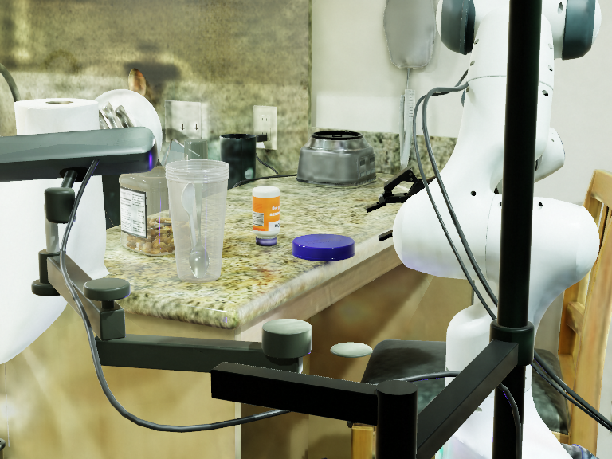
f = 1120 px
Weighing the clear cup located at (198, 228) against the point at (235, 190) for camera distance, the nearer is the clear cup located at (198, 228).
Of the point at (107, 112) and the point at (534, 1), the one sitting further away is the point at (107, 112).
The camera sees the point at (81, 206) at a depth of 1.8 m.
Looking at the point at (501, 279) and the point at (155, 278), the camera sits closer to the point at (501, 279).
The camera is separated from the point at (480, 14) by 1.5 m.
